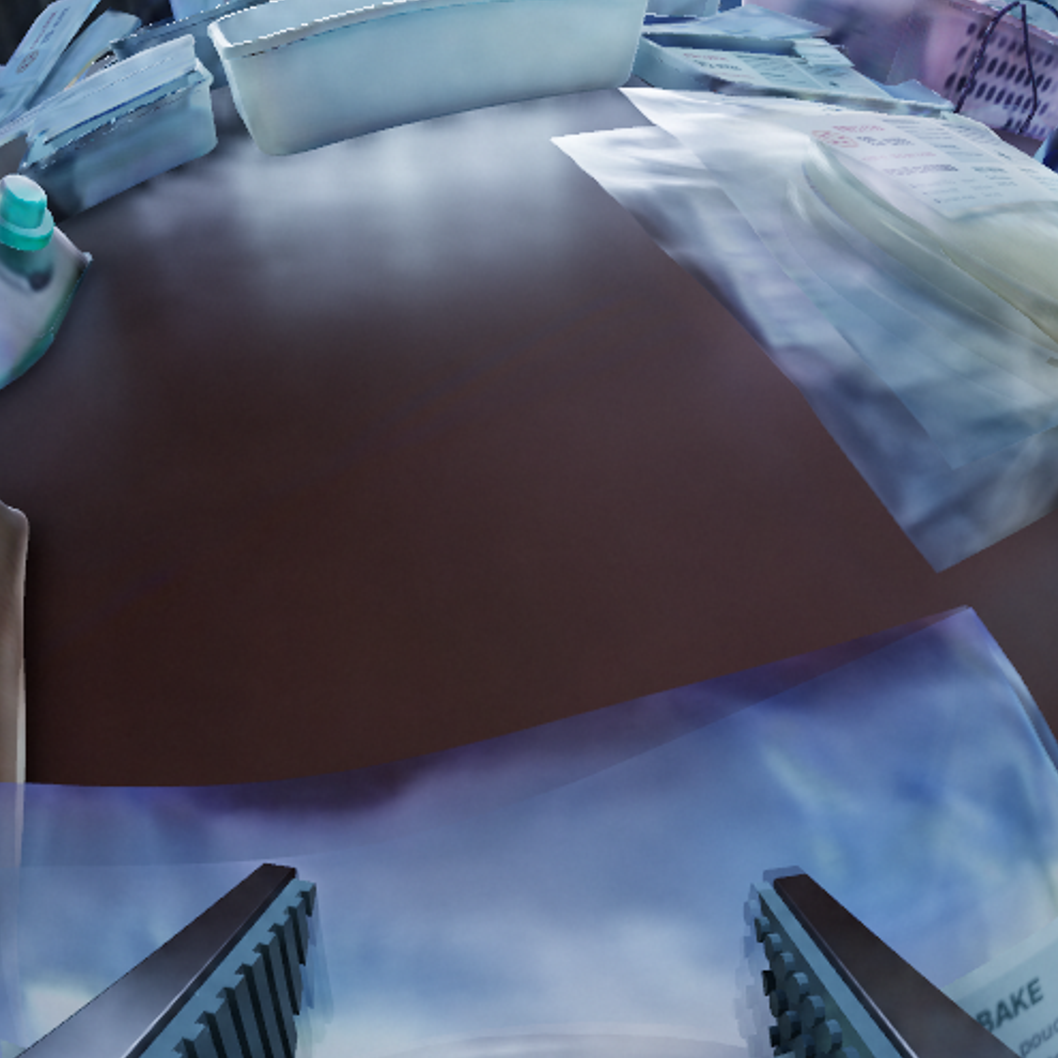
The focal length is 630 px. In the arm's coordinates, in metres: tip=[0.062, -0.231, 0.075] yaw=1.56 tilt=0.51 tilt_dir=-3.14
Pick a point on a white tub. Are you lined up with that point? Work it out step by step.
White tub: at (543, 26)
Going straight down, the gripper lands at: (530, 956)
Error right in the picture: about 0.002 m
Error up in the picture: about 0.306 m
Picture right, in the arm's axes = (cos(yaw), sin(yaw)) = (cos(1.56), sin(1.56)) = (0.011, 1.000)
Picture up, in the arm's axes = (-sin(yaw), cos(yaw)) = (-1.000, 0.011)
Move = error right * picture right + error up * picture up = 0.002 * (0.011, 1.000) + 0.306 * (-1.000, 0.011) = (-0.306, 0.005) m
New position = tip + move = (0.062, -0.231) + (-0.306, 0.005) = (-0.244, -0.226) m
Distance to move = sqrt((-0.306)^2 + 0.005^2) = 0.306 m
Lined up (within 0.02 m)? 0.306 >= 0.02, so no
